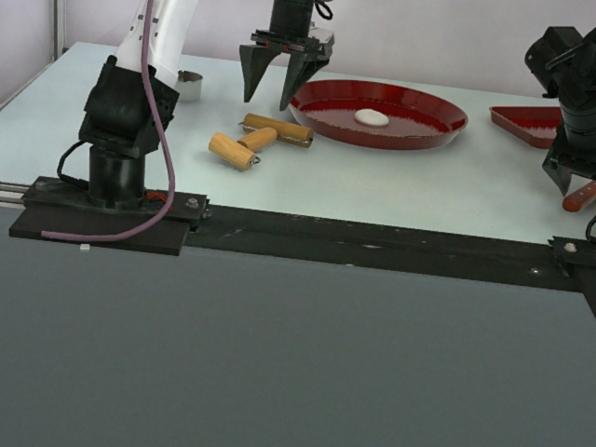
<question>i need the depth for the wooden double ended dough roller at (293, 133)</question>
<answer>The z-distance from the camera to the wooden double ended dough roller at (293, 133) is 1.31 m.</answer>
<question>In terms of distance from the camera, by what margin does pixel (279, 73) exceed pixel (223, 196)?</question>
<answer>The camera's distance to pixel (279, 73) is greater than its distance to pixel (223, 196) by 0.58 m.</answer>
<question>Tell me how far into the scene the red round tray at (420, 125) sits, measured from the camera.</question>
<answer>Measured from the camera, the red round tray at (420, 125) is 1.48 m away.</answer>
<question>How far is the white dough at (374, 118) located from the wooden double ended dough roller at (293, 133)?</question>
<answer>Straight-line distance, the white dough at (374, 118) to the wooden double ended dough roller at (293, 133): 0.20 m.</answer>
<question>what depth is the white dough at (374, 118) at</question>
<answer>From the look of it, the white dough at (374, 118) is 1.45 m from the camera.</answer>
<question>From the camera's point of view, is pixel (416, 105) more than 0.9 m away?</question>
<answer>Yes.</answer>
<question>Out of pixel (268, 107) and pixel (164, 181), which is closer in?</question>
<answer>Between pixel (268, 107) and pixel (164, 181), the lens is nearest to pixel (164, 181).</answer>
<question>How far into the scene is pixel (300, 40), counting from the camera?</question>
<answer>The camera sees pixel (300, 40) at a depth of 1.23 m.</answer>
